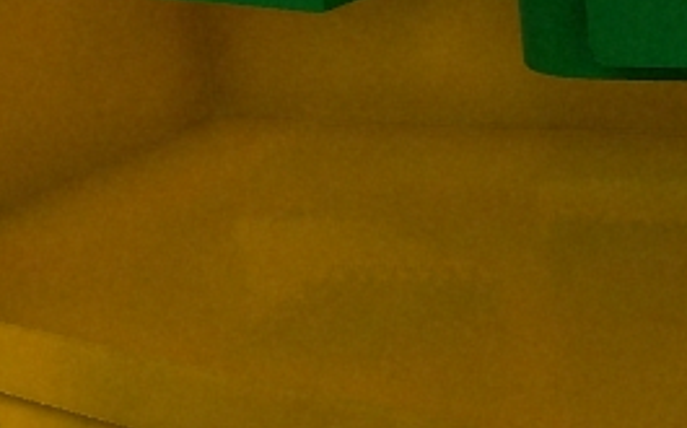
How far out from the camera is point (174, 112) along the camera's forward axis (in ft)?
0.714

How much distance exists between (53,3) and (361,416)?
10.3 centimetres

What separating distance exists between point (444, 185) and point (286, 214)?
21 mm

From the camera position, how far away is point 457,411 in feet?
0.371

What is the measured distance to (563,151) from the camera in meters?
0.176

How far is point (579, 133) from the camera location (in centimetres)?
18.2

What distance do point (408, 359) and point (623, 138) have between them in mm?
66

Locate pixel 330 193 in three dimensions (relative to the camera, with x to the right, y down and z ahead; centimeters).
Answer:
(-0.2, -0.3, 17.5)

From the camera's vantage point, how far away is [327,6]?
0.537ft

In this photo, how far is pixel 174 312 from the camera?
14.4cm

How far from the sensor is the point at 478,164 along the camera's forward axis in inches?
6.95

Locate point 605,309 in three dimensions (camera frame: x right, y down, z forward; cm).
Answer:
(2.5, 0.9, 12.8)

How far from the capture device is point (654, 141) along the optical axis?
0.571ft

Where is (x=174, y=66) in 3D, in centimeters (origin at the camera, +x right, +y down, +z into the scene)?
(-2.8, -2.5, 21.7)

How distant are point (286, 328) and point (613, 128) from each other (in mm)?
66

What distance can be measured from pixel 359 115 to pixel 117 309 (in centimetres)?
7.1

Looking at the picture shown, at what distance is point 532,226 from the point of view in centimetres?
15.2
